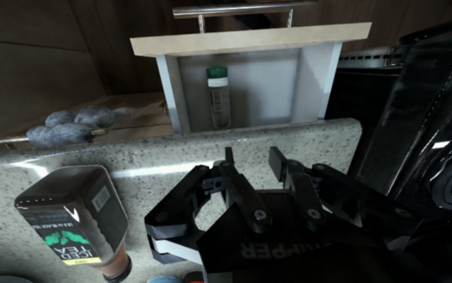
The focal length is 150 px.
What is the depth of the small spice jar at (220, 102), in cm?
30.0
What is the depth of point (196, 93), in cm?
31.6
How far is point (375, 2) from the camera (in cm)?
85.5
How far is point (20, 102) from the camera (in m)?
0.469
